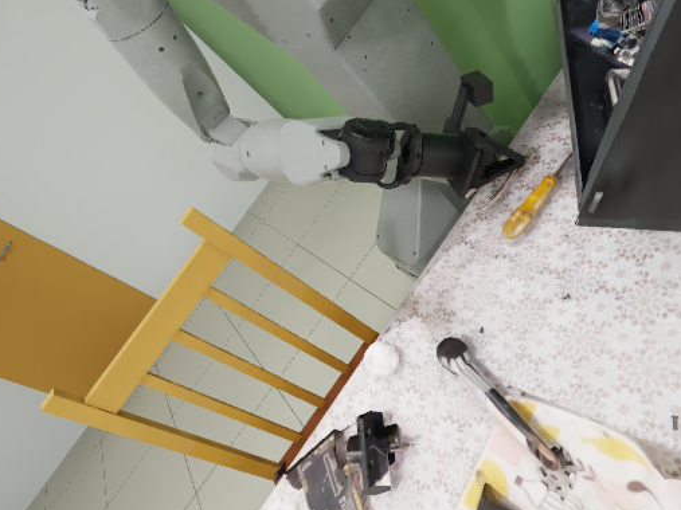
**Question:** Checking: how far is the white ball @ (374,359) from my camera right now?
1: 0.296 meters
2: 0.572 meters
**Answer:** 2

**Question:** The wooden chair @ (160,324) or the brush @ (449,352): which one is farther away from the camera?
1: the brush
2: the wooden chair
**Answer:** 2

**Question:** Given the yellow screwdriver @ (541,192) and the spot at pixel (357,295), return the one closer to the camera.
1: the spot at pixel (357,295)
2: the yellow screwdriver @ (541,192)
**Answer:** 2

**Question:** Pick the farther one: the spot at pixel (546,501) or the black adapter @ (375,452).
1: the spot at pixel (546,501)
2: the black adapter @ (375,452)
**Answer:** 2

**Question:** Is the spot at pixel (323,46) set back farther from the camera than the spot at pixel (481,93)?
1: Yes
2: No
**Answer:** 1

